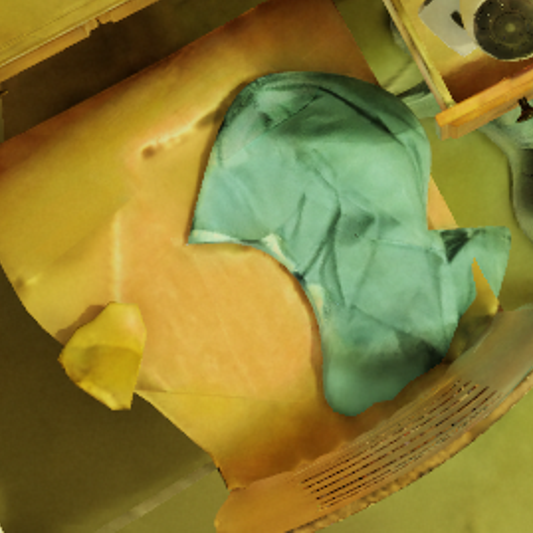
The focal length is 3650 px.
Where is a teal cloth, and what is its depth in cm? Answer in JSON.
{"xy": [383, 310], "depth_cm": 393.9}
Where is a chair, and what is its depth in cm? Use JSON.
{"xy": [117, 187], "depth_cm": 401.6}
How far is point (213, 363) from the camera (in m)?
3.99
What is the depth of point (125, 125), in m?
4.02
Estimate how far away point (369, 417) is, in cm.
393.9
